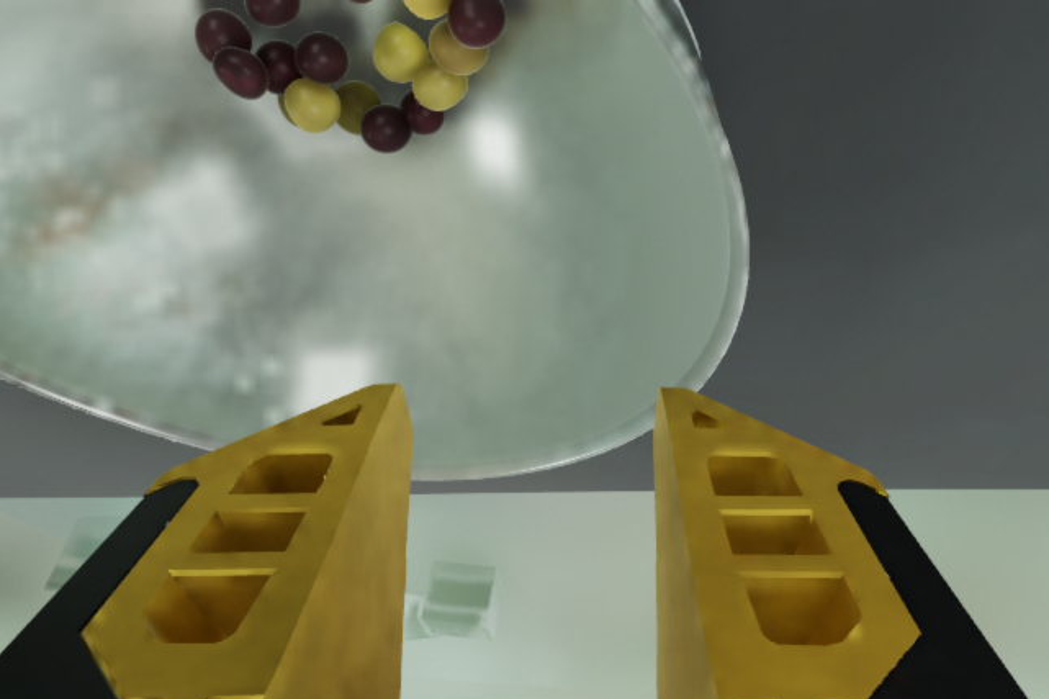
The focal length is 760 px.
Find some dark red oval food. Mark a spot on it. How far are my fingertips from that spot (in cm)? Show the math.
Where the fingertips would meet: at (531, 413), depth: about 12.6 cm
Dark red oval food: at (210, 33), depth: about 20.0 cm
Forward = object depth - fingertip depth = 20.0 - 12.6 = 7.4 cm
Right of the fingertips: about -8.9 cm
Down from the fingertips: about -9.4 cm
Distance = sqrt(forward^2 + right^2 + down^2) = sqrt(7.4^2 + (-8.9)^2 + (-9.4)^2) = 14.9 cm
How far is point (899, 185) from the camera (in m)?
0.235
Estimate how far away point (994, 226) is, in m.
0.245
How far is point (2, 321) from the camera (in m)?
0.209
